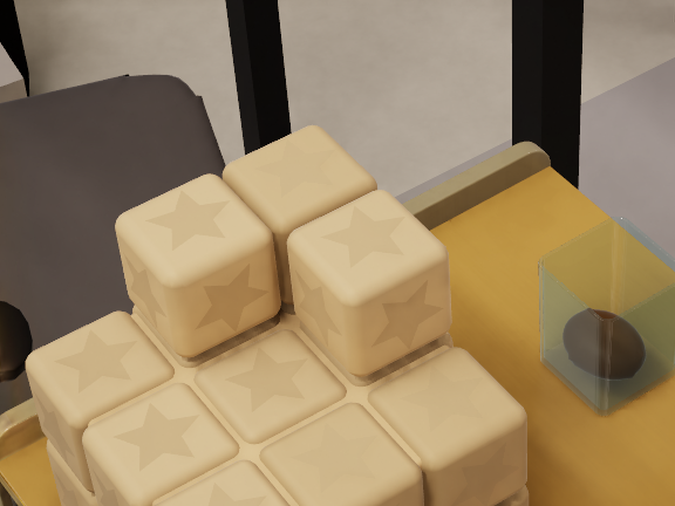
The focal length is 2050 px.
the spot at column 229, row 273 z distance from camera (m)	0.965
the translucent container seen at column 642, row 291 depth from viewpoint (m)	1.119
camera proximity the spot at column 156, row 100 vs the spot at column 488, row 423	spot at column 488, row 423
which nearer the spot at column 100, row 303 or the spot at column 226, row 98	spot at column 100, row 303
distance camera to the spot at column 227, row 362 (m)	0.989
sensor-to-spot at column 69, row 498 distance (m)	1.047
